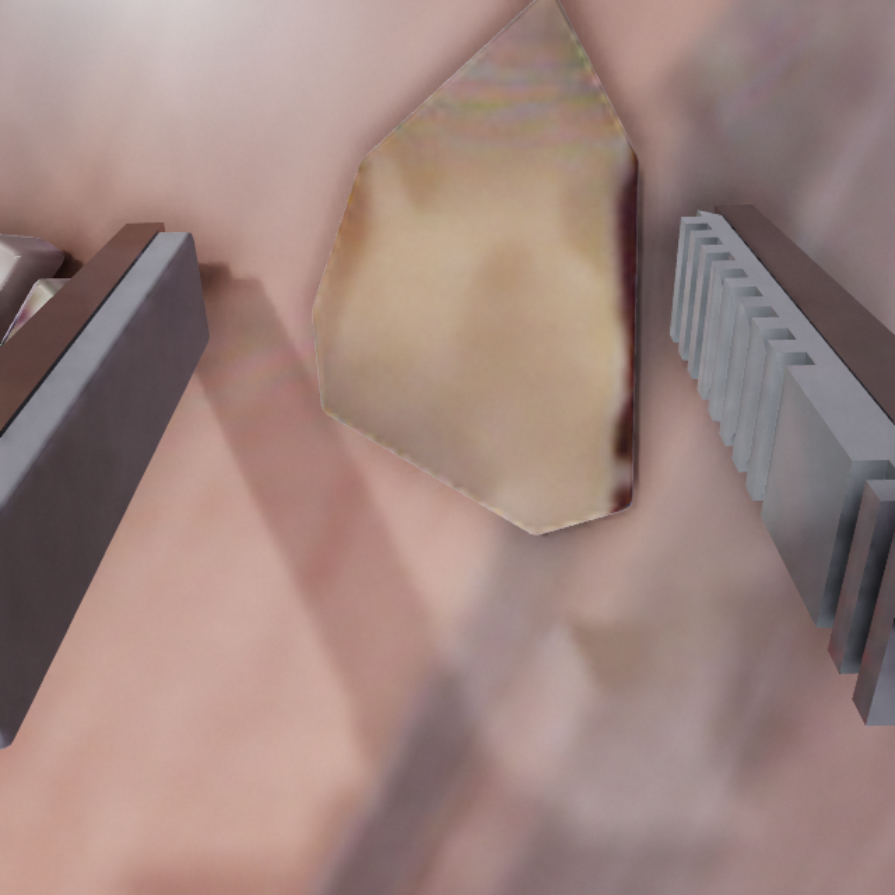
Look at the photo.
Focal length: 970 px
What forward distance along the approach axis separates the fingertips from the spot at (x=442, y=130)? Answer: 10mm
Tell me the gap between the fingertips and the spot at (x=548, y=28). Answer: 27mm
vertical offset, wrist-cam image, gripper line to the spot at (x=442, y=130) Answer: up 12mm
The spot at (x=399, y=214) is the target. How far do I shift sideways and vertically to align? Answer: left 4mm, up 4mm
Compute the depth of the spot at (x=399, y=214) in camera coordinates. Answer: 100mm
